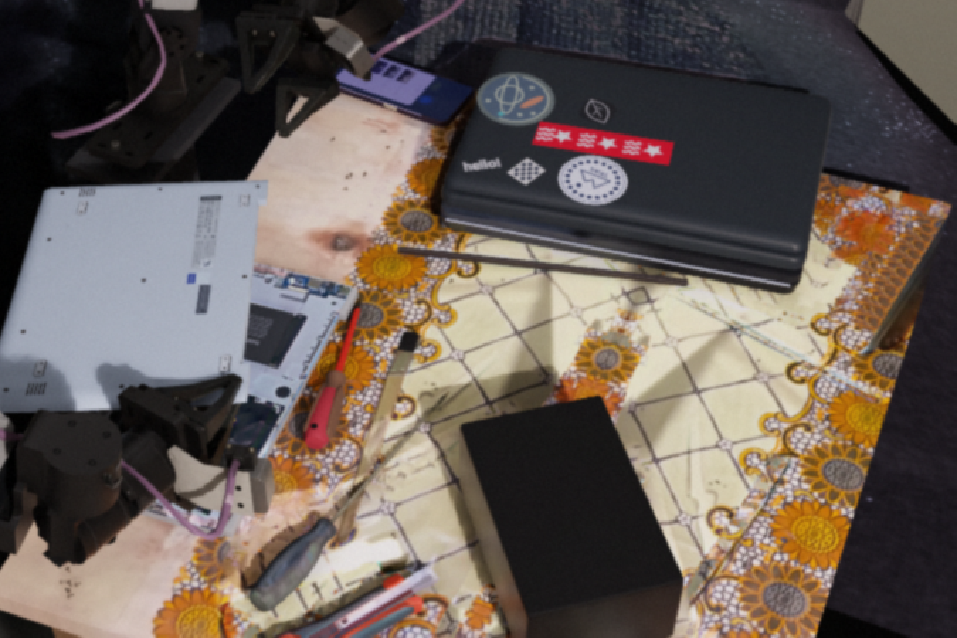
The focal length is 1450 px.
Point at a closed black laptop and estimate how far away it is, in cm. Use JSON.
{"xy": [688, 158], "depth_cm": 152.0}
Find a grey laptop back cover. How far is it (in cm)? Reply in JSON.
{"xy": [149, 262], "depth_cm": 134.7}
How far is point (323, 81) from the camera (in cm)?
155.9
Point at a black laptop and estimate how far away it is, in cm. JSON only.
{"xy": [501, 226], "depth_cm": 151.1}
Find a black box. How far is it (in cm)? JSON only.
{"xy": [559, 512], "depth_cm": 118.0}
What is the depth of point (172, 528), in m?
1.28
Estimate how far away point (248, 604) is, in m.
1.23
